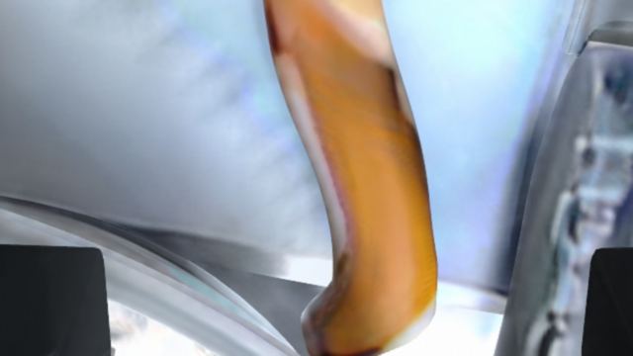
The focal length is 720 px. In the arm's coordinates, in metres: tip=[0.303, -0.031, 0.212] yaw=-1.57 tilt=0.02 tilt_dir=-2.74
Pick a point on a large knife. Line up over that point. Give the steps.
Large knife: pixel (391, 287)
Where the gripper would land: (325, 110)
Offset right in the picture ≈ 0.019 m
Offset up in the picture ≈ -0.051 m
Picture right, in the arm's axes = (cos(yaw), sin(yaw)) = (cos(-1.57), sin(-1.57)) = (0.001, -1.000)
Picture up, in the arm's axes = (-sin(yaw), cos(yaw)) = (1.000, 0.001)
Move = offset right × picture right + offset up × picture up = 0.019 × (0.001, -1.000) + (-0.051) × (1.000, 0.001) = (-0.051, -0.019) m
Target = tip + move = (0.303, -0.031) + (-0.051, -0.019) = (0.252, -0.050) m
Length of the move = √((-0.051)² + (-0.019)²) = 0.054 m
Lined up to begin with (within 0.02 m)? 0.054 ≥ 0.02, so no
